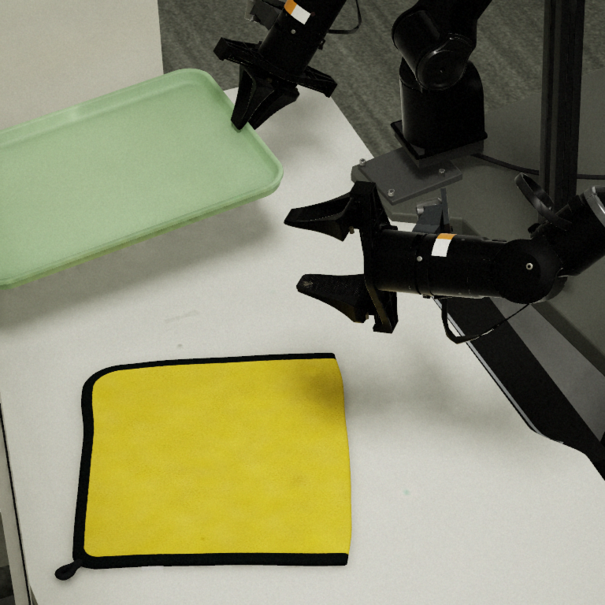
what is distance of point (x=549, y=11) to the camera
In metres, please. I'd say 2.18 m.
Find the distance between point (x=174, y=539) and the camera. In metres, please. That's 2.20 m.
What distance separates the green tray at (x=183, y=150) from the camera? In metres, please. I'd estimate 2.47 m.
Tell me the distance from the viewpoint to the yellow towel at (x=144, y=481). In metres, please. The depth is 2.26 m.
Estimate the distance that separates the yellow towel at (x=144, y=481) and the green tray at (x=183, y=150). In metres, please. I get 0.42 m.
